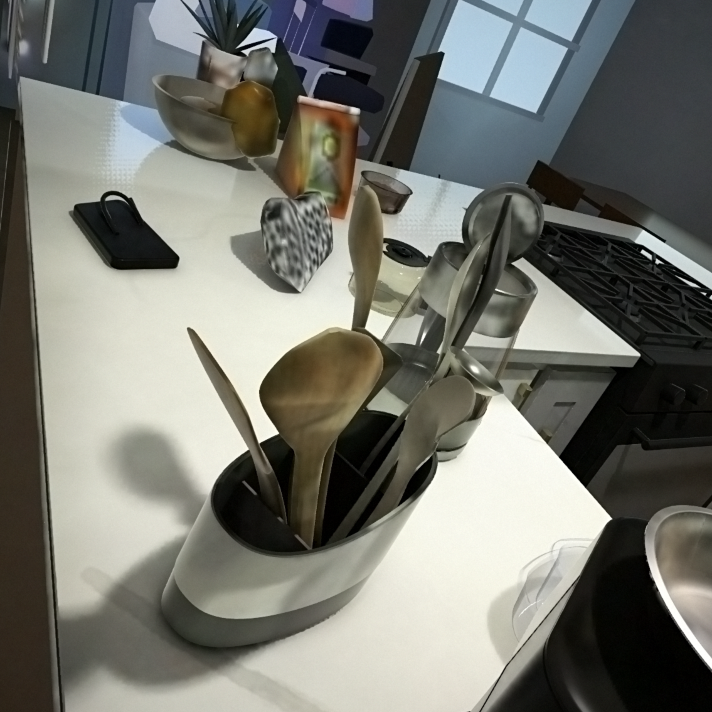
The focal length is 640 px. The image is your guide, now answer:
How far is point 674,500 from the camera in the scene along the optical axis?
5.934 ft

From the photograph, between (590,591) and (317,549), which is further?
(317,549)

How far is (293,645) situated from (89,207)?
71.9 centimetres

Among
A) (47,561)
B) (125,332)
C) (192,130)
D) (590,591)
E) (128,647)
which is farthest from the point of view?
(192,130)

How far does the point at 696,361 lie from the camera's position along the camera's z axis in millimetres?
1412

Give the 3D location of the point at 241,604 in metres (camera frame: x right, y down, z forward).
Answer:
(-0.078, 0.169, 0.436)

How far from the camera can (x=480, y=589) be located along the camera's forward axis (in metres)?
0.621

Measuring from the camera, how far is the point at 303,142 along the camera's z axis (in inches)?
51.10

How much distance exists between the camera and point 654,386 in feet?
4.449

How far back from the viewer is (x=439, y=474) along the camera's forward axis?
74.6 centimetres

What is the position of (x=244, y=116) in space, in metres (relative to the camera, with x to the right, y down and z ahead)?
(-0.225, -0.484, 1.270)

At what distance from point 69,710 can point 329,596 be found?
7.33 inches

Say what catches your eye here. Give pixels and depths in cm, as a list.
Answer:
- orange container (331, 135): 132.2 cm
- bowl (215, 140): 130.0 cm
- oven glove (295, 224): 99.3 cm
- range grates (585, 252): 176.7 cm
- wooden spoon (325, 361): 30.3 cm

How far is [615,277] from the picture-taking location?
1.686 meters

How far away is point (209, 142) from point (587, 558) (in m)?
1.200

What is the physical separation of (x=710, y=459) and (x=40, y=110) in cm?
183.0

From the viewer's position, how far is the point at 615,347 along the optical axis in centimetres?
131.5

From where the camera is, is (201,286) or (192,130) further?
(192,130)
